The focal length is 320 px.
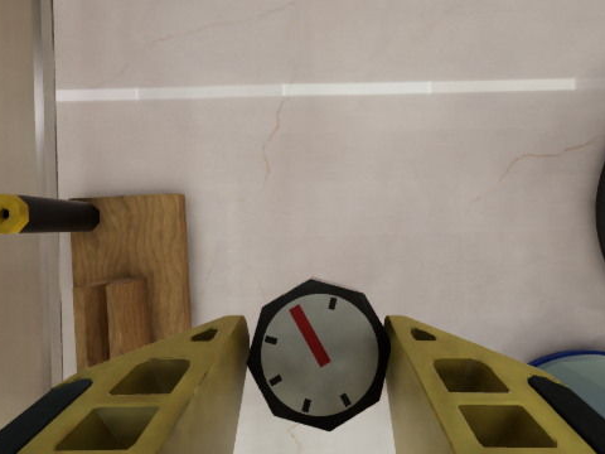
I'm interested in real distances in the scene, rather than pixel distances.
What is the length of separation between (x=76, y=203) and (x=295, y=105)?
19.0 cm

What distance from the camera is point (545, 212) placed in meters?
0.267

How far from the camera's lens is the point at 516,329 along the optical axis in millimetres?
269

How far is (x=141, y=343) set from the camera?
0.262 m

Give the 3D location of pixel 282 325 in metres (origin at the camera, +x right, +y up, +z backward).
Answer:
(-0.004, -0.025, -0.080)

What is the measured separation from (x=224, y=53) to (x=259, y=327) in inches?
10.83

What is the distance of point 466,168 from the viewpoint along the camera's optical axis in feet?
0.889

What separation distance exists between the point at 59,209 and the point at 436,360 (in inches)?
10.43

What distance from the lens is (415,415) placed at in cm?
5.9

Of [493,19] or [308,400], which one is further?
[493,19]

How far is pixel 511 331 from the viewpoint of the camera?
0.882 ft

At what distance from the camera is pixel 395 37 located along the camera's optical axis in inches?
10.82

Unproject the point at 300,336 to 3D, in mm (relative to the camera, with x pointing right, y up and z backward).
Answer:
(0, -27, -80)

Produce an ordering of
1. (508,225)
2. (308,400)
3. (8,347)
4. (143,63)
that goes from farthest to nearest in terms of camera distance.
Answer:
(8,347), (143,63), (508,225), (308,400)

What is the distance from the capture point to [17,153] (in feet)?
1.095

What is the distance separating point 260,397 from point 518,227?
0.272 metres

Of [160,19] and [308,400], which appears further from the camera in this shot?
[160,19]

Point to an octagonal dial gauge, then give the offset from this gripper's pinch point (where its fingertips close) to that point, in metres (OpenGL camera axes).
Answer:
[339,346], offset (0.004, -0.003, 0.010)

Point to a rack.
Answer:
(112, 264)
